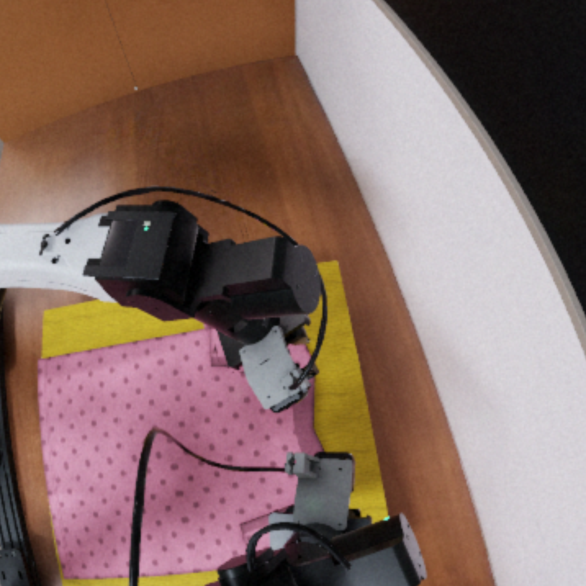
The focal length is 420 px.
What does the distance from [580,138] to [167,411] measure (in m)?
0.544

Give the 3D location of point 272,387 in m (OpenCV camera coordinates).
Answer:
(-0.021, 0.094, 0.409)

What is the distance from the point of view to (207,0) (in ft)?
2.414

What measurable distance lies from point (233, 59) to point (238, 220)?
18.65 inches

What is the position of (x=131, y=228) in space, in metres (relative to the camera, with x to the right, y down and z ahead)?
(-0.123, -0.051, 0.301)

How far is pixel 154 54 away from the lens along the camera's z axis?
82.5cm

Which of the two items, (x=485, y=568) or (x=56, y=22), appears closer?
(x=485, y=568)

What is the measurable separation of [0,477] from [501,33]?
0.900 metres

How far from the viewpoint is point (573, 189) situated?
0.816 feet

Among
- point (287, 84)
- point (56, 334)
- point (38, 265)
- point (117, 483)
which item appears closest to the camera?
point (38, 265)

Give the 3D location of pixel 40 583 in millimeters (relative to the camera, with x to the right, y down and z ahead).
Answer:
(-437, 475, 486)

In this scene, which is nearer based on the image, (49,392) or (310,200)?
(49,392)

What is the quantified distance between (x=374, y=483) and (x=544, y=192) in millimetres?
398

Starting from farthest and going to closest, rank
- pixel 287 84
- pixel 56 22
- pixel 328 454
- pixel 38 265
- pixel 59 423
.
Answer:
pixel 287 84 > pixel 56 22 > pixel 59 423 > pixel 328 454 > pixel 38 265

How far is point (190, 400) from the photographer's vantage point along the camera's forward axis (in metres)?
0.532

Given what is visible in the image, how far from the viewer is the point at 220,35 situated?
829 mm

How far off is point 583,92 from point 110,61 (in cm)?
94.0

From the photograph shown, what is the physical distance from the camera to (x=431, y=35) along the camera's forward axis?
1.204 ft

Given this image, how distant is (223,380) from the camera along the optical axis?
54.1cm

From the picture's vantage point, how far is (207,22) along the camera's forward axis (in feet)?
2.582

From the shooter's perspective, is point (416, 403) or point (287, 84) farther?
point (287, 84)

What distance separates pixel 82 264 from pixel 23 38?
76.6 centimetres

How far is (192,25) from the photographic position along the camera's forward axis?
2.572 feet
